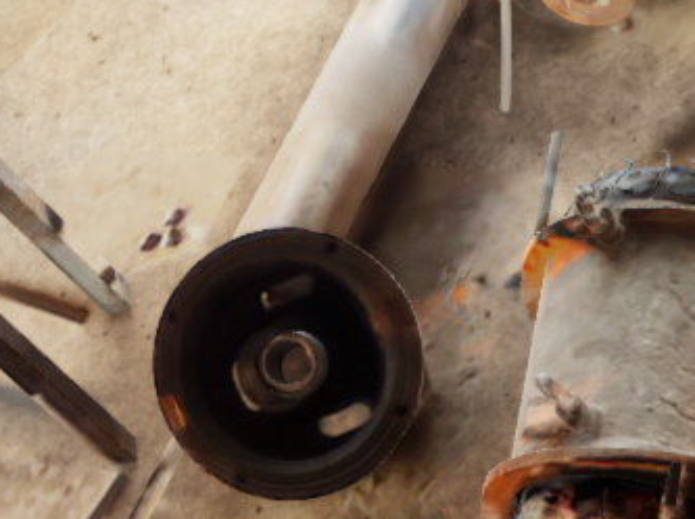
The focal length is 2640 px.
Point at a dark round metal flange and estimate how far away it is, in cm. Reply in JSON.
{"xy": [291, 297], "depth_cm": 258.7}
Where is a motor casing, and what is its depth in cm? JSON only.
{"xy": [654, 369], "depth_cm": 214.8}
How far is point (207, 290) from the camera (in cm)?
256.0
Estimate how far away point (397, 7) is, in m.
2.766
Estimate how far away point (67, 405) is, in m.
2.636
